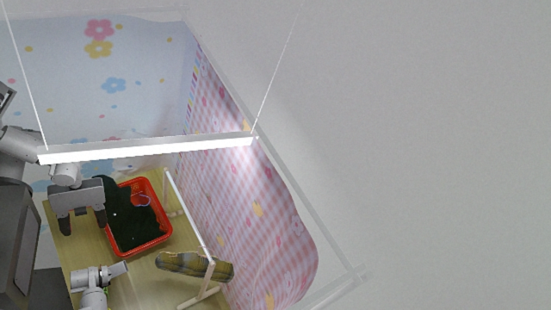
Depth of the drying rack at (166, 189) from the viewer, in centimetres? Spell it out.
=> one hundred fifty-eight centimetres
Which is the more faraway one, pixel (124, 219) or the yellow plaid shirt at (197, 269)?
=> pixel (124, 219)
I'd like to know the distance between the red plastic basket at (159, 209) and the yellow plaid shirt at (197, 269). Report lengths in centimetres. Spell it out.
=> forty-one centimetres
Give me the range from the camera to the red plastic basket at (159, 209). Report lengths in centimetres. Spell it out.
=> one hundred seventy-two centimetres
What's the distance from my viewpoint to pixel (12, 136), in centimetres? Spell it out.
=> ninety-nine centimetres
Which is the closer of the two, pixel (81, 207) or pixel (115, 207)?
=> pixel (81, 207)
